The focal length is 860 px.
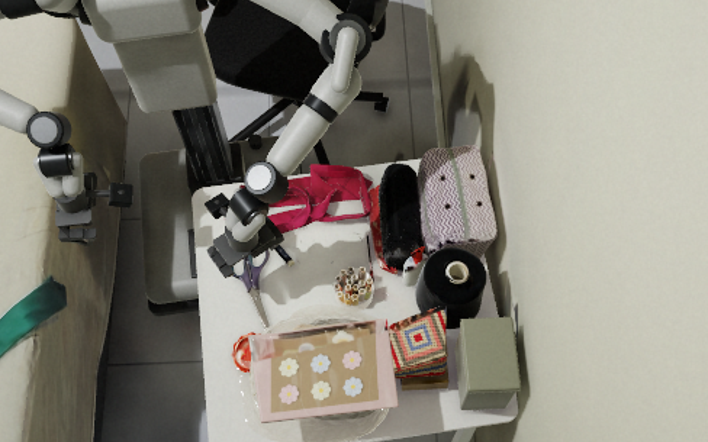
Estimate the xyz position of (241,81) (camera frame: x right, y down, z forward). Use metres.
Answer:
(-0.308, -0.381, 2.360)

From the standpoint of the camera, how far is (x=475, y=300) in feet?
5.361

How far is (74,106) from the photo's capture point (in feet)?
6.679

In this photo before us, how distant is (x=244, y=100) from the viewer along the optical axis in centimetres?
287.2

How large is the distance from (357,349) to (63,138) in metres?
0.643

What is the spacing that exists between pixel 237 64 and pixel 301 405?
3.711 ft

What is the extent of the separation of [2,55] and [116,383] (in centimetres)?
97.1

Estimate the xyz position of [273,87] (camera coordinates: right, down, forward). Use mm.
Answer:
(-219, -362, 2343)

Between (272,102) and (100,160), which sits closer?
(100,160)

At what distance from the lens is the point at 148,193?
2.496 meters

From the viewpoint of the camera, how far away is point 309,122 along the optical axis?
148.7cm

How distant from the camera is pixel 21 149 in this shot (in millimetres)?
1899

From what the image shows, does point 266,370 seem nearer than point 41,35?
Yes

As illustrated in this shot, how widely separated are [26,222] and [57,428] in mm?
442

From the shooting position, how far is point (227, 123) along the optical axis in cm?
283.3

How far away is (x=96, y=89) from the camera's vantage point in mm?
2221

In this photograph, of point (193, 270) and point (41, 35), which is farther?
point (193, 270)
